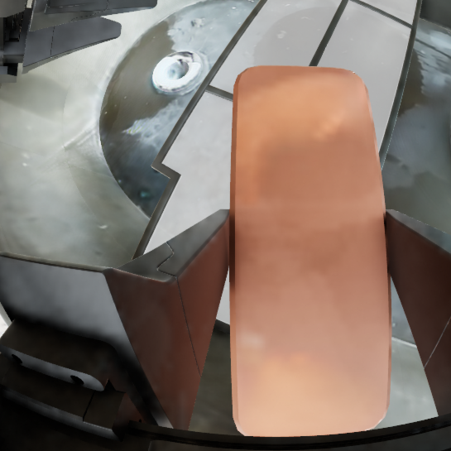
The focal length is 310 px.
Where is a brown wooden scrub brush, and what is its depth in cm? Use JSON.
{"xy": [280, 114], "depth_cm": 11.1}
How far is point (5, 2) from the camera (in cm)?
6.8
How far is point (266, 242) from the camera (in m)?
0.098
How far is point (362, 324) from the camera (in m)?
0.091
